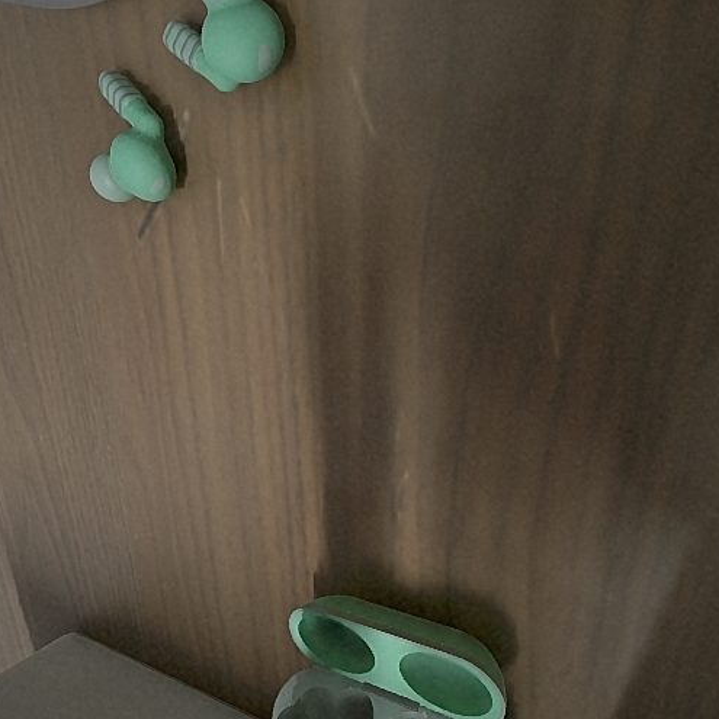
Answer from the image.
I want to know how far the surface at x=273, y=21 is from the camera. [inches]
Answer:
4.7 in
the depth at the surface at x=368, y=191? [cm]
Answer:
12.6 cm
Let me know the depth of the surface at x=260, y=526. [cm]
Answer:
17.2 cm
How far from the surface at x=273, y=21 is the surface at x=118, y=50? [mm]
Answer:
54 mm
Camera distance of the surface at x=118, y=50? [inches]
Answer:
6.0 in
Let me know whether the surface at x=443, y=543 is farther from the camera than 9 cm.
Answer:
yes
